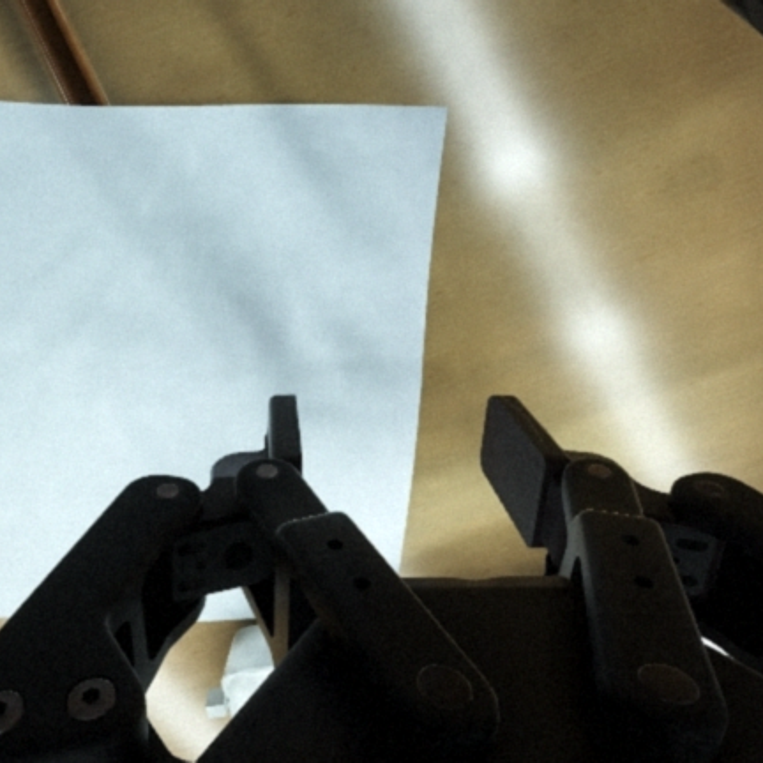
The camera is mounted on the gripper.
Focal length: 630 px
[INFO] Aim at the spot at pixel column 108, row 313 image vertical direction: up
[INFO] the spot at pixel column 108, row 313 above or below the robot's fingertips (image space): above
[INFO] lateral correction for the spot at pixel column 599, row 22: right
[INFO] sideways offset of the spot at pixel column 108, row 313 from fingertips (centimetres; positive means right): -7.6
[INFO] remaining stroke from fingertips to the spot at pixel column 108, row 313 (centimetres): 2.0
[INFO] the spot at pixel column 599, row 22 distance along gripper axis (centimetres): 2.3
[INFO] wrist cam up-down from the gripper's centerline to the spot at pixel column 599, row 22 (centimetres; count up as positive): +9.8
